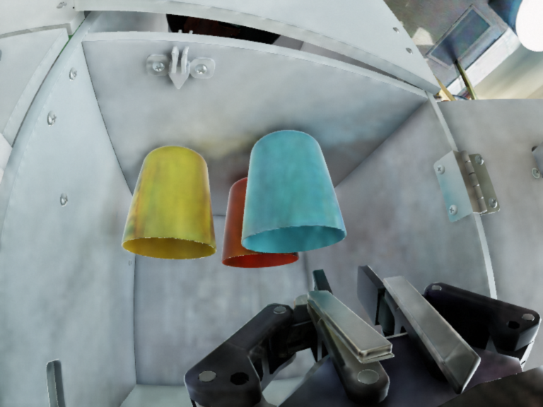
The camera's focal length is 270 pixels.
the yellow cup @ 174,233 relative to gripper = 10.8 cm left, 2.6 cm up, 1.6 cm forward
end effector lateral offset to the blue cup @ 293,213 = 3.0 cm left
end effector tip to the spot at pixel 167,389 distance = 25.7 cm
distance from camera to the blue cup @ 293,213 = 16.8 cm
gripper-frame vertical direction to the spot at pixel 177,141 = Up
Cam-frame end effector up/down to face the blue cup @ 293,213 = Up
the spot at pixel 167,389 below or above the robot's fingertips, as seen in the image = Below
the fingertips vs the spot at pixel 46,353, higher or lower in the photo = Higher
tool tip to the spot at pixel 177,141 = 16.5 cm
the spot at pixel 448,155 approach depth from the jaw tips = 1.1 cm
